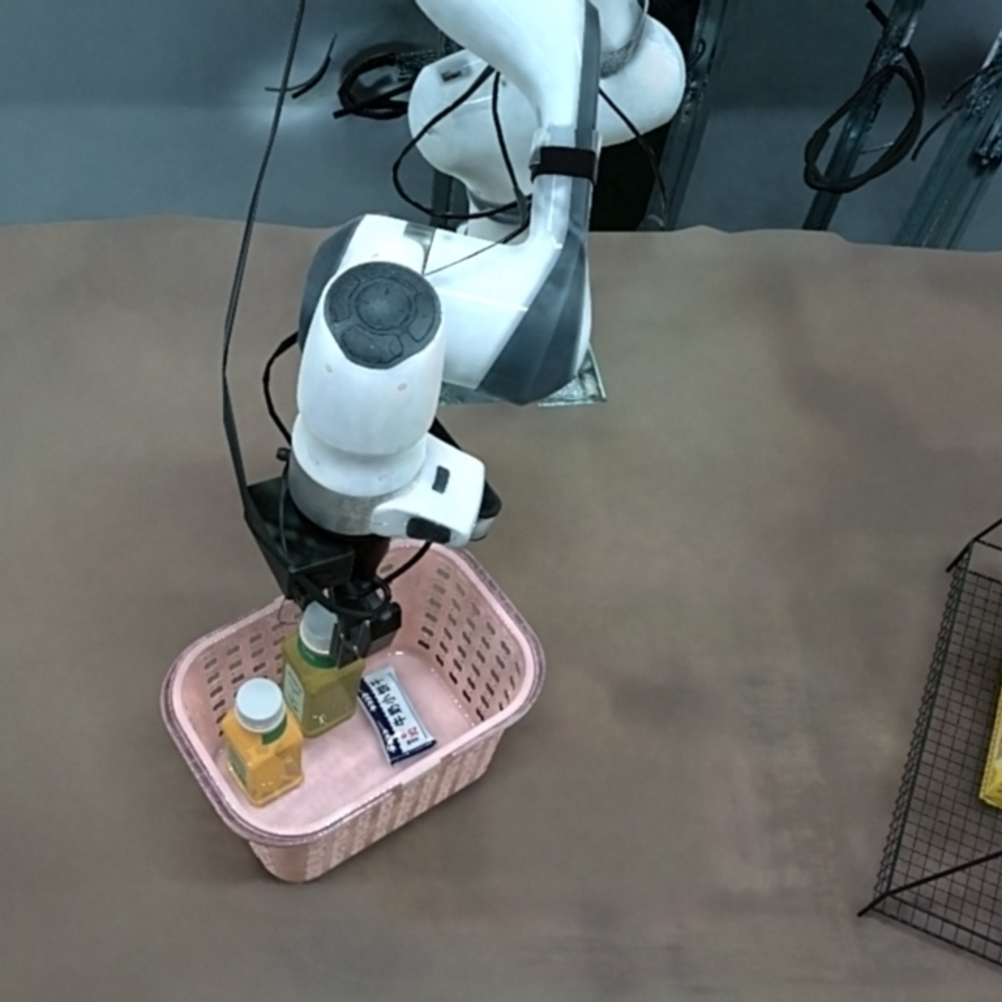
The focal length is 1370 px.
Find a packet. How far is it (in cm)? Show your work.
Position in the image: (392, 706)
Edges: (374, 673), (414, 755)
Size in the image = sqrt((414 - 374)^2 + (755 - 673)^2) = 91 px
Physical size: about 8.8 cm
Distance from the camera = focal length * physical size / size in the image = 1370 * 8.8 / 91 = 132.5 cm
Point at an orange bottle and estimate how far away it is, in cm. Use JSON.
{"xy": [258, 773], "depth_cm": 117.0}
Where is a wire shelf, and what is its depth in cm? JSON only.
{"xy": [887, 890], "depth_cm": 113.9}
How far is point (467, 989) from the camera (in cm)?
115.1
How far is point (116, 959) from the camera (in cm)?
116.0
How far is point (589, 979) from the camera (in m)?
1.16
